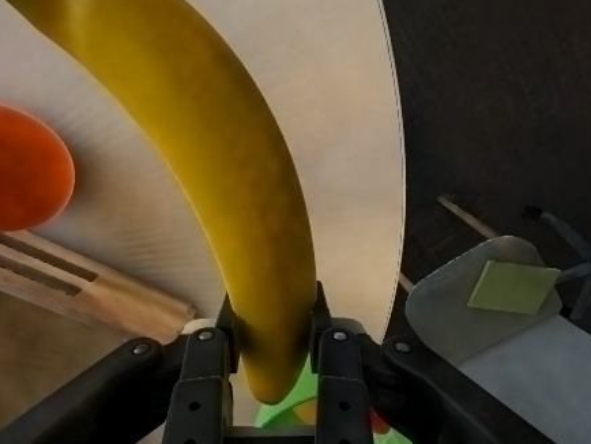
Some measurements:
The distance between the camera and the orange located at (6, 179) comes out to 145 mm.
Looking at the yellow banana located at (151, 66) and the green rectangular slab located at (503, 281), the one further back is the green rectangular slab.
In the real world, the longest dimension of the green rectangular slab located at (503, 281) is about 247 mm.
